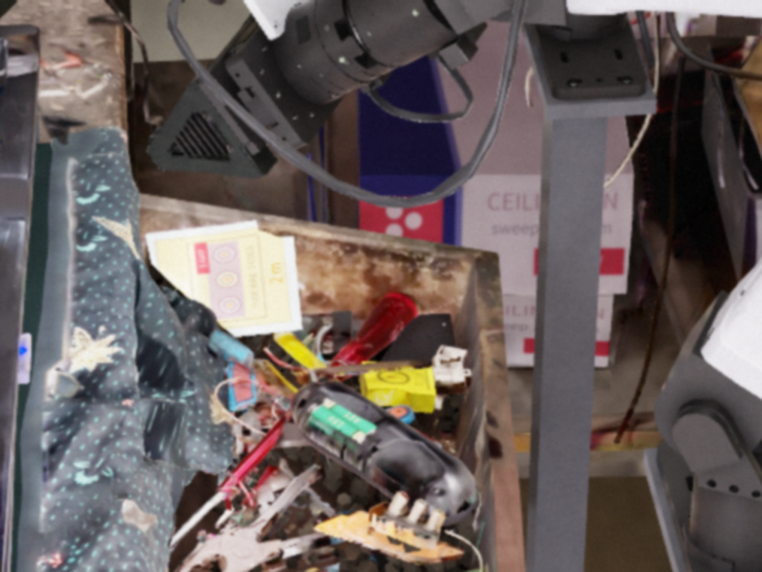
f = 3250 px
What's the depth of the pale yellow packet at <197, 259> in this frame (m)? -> 2.39
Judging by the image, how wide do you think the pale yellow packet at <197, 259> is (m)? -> 0.09
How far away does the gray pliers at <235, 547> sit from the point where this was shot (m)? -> 2.17
